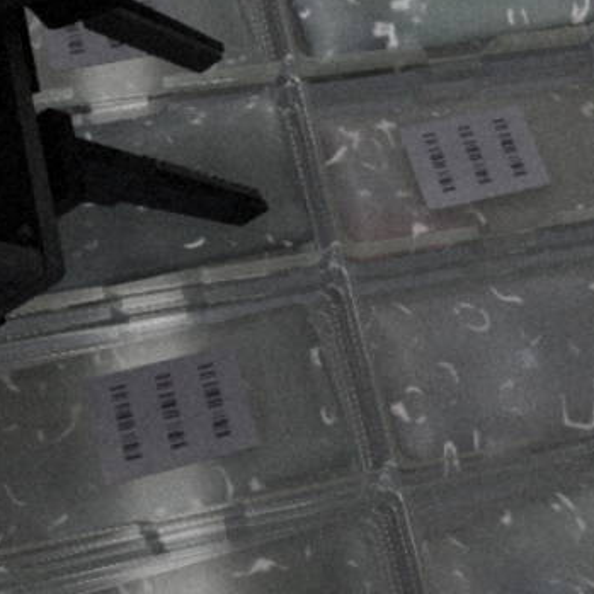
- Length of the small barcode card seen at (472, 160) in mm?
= 52
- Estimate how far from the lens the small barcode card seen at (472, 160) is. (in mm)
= 454
